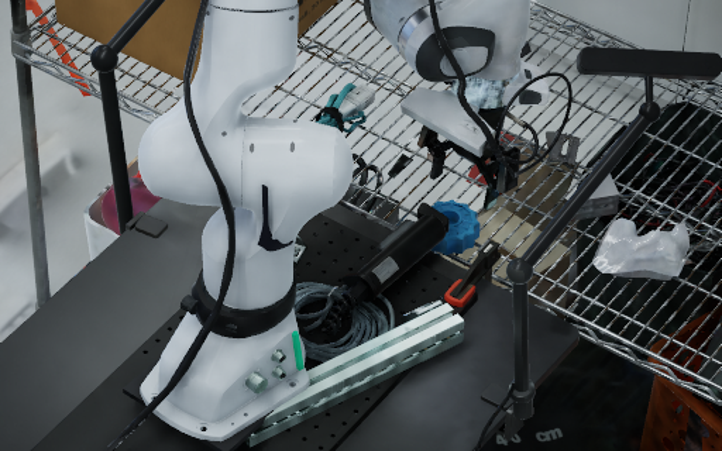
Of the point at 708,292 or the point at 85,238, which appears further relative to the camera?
the point at 85,238

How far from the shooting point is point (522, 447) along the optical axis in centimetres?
396.3

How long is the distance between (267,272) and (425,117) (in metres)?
0.40

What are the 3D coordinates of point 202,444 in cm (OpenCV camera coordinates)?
(-19.9, 27.5, 349.0)

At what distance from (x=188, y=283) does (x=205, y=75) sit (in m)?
0.53

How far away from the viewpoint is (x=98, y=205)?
4.53m

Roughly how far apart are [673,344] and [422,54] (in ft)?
1.99

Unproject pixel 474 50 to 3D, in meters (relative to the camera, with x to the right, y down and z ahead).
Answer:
(0.146, -0.226, 3.579)

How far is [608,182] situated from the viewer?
3.86 meters

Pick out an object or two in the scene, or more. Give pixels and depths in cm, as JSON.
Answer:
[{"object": "small grey bracket", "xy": [574, 140], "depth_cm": 394.7}, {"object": "black cylinder", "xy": [406, 241], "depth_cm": 369.4}, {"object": "white plastic bag", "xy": [618, 257], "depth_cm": 376.4}]

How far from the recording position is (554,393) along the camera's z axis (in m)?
4.03

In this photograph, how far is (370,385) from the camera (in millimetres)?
3558

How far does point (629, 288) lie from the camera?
4.03 meters

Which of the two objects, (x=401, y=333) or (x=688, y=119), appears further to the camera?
(x=688, y=119)

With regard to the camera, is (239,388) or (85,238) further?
(85,238)

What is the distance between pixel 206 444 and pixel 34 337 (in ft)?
1.07

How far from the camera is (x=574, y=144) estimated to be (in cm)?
394.8

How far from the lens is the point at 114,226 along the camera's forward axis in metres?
4.45
